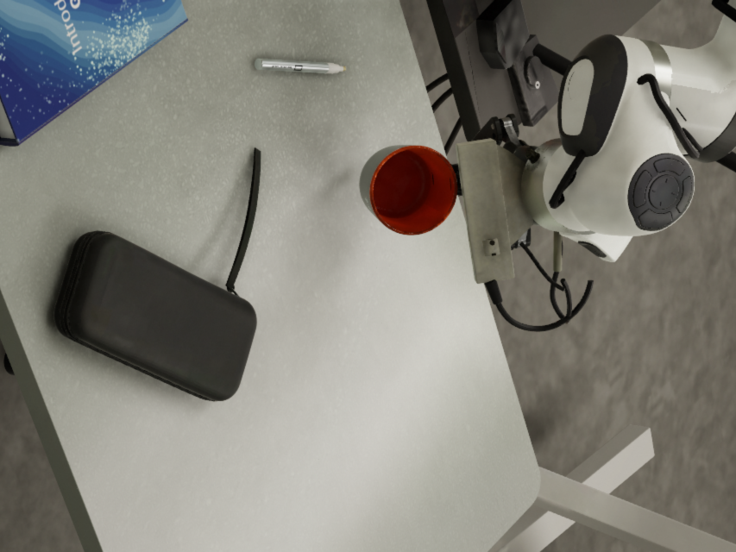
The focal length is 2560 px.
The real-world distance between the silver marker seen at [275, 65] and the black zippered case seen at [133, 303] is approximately 0.31 m.
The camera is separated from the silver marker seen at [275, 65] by 2.48 m.
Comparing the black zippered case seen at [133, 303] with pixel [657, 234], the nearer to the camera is the black zippered case seen at [133, 303].
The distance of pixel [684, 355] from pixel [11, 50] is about 2.45 m.
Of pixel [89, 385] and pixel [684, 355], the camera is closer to pixel [89, 385].
